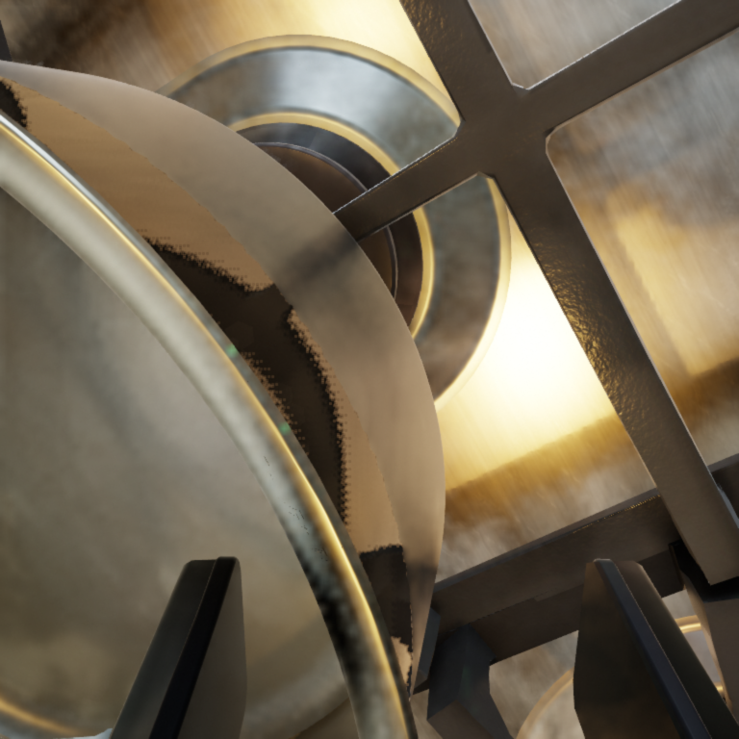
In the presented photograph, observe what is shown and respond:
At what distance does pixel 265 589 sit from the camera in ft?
0.60

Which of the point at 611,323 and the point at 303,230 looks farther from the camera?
the point at 611,323

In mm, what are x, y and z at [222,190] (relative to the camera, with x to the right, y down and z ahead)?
(-20, -24, 109)

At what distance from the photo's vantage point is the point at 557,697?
273 mm

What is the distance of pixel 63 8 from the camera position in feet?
0.79

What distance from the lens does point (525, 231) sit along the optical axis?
161 mm

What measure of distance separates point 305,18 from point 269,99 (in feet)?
0.09

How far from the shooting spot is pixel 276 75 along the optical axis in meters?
0.23

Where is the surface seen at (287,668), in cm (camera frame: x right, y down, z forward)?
(-1.9, 6.9, 18.7)

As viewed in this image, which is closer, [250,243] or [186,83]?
[250,243]

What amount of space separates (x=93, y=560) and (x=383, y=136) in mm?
133

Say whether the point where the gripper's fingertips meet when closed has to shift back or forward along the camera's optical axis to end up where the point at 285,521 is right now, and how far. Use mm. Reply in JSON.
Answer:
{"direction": "back", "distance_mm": 34}

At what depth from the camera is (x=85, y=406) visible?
17.8 cm

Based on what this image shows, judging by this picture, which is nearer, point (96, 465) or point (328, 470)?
point (328, 470)

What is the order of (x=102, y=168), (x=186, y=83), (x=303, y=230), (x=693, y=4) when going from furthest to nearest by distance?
(x=186, y=83)
(x=693, y=4)
(x=303, y=230)
(x=102, y=168)

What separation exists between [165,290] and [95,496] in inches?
5.29

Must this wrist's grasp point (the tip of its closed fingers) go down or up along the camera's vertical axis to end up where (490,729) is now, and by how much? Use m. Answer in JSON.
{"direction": "down", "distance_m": 0.055}

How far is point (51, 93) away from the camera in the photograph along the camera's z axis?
3.98 inches

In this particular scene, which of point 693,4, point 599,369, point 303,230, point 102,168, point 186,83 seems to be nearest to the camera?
point 102,168

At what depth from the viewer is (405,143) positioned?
225 mm

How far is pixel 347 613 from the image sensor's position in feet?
0.22

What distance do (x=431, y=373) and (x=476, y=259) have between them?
37 mm

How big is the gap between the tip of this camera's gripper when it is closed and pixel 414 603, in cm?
0.9

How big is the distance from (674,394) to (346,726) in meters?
0.14

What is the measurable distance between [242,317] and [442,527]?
3.16 inches

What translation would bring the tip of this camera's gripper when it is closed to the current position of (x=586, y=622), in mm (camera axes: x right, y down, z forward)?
(21, -1, -4)

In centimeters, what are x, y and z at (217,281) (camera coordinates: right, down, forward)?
(-1.6, -0.9, 8.5)
